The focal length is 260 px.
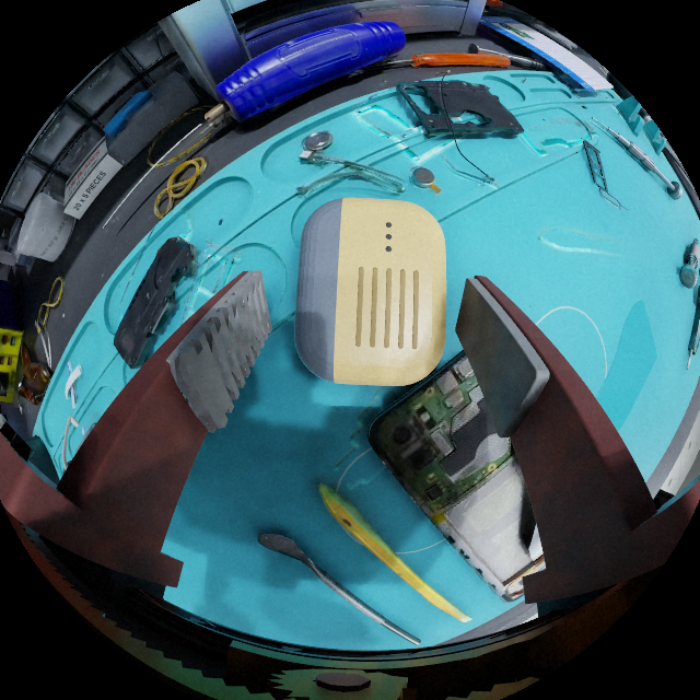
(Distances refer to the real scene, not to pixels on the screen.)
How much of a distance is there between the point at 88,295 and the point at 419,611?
28.4 centimetres

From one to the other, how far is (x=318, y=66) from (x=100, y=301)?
7.06 inches

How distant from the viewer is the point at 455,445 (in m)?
0.087

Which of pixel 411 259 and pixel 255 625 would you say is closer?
pixel 411 259

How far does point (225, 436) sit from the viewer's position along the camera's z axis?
0.099 m

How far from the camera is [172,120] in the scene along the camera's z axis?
0.356 feet

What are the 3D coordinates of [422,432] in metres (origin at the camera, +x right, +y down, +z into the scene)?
(0.026, 0.030, 0.089)

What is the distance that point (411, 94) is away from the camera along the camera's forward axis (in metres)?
0.096

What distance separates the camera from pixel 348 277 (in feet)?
0.239

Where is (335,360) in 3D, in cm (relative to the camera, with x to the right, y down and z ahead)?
(-0.4, 0.3, 7.4)

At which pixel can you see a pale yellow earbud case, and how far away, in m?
[385, 266], 0.072 m

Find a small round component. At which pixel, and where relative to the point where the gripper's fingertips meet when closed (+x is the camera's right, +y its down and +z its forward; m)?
[323,142], offset (-0.016, -0.082, 0.021)

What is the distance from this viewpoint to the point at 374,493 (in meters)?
0.095

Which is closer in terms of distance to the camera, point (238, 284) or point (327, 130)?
point (238, 284)

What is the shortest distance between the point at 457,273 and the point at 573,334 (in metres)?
0.065

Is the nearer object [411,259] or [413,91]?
[411,259]

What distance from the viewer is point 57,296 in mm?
114

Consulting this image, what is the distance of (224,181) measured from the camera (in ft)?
0.327

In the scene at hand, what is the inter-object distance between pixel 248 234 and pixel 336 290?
0.182 feet
